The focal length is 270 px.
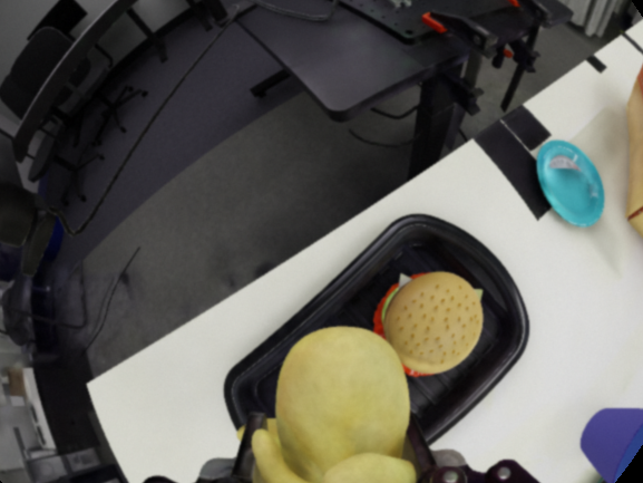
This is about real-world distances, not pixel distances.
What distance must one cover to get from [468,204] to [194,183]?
1.365 meters

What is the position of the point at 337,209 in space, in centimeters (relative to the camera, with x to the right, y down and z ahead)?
(6.3, -13.0, 109.2)

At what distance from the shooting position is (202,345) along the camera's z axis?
0.808 ft

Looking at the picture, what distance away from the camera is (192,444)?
219 mm

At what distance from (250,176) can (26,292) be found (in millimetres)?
1543

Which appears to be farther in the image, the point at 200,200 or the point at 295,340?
the point at 200,200

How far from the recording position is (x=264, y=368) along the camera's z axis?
0.215 meters

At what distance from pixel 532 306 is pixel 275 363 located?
23.5 centimetres

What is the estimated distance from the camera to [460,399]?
16.7cm

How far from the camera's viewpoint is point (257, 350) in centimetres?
20.3

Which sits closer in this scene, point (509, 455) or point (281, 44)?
point (509, 455)

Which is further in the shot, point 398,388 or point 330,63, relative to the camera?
point 330,63

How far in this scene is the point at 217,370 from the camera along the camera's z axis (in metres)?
0.236

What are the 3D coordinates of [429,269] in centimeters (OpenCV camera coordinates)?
(9.1, 2.4, 21.7)

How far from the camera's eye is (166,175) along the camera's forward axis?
1.370 m

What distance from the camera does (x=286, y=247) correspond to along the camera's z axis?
1.097 meters

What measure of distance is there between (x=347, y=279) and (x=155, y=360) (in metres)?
0.241
